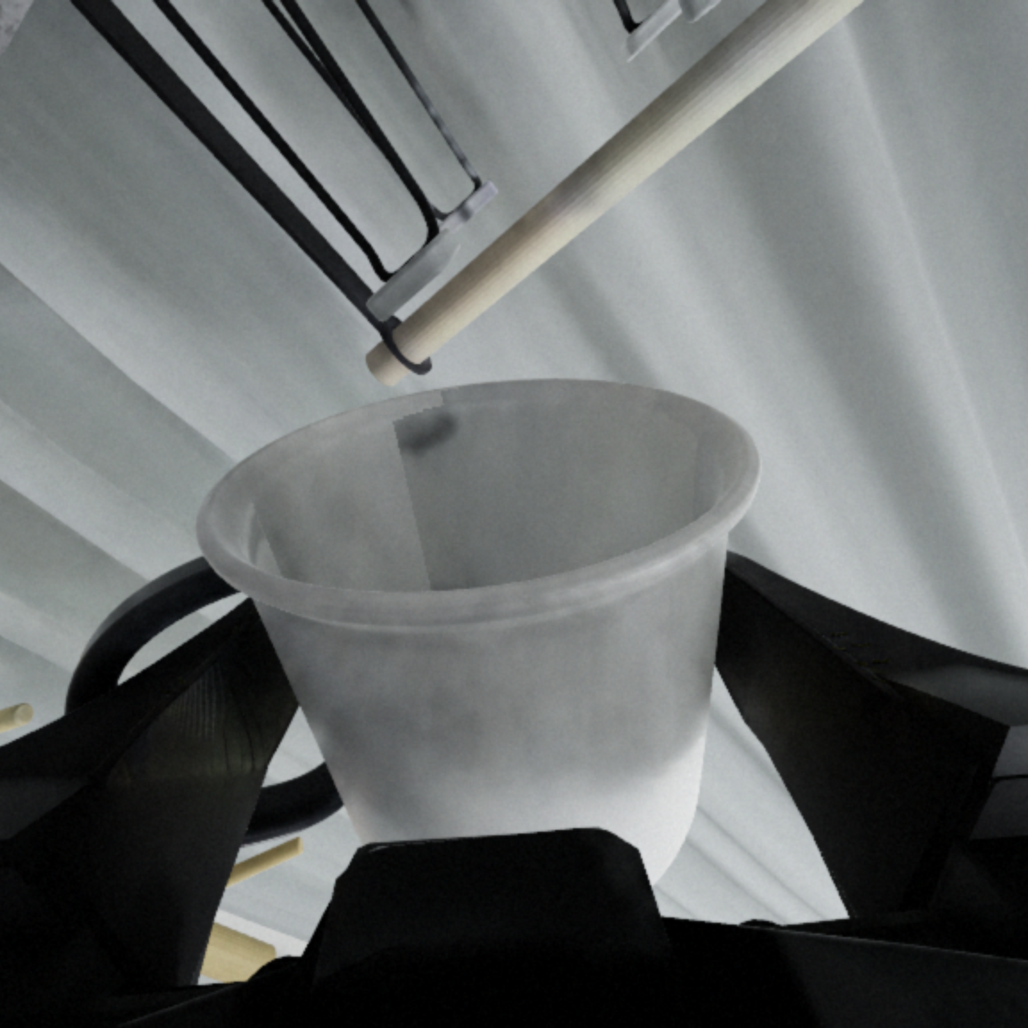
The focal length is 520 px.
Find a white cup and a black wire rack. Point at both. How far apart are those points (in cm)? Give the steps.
White cup: pixel (500, 516), depth: about 15.1 cm
Black wire rack: pixel (393, 354), depth: about 16.0 cm
Offset across the image: about 6.0 cm
Depth offset = 16.0 - 15.1 = 0.9 cm
Total distance = sqrt(offset across the image^2 + depth offset^2) = sqrt(6.0^2 + 0.9^2) = 6.1 cm
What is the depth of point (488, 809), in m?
0.08
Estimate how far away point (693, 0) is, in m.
0.08
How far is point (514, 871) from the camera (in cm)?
3.1
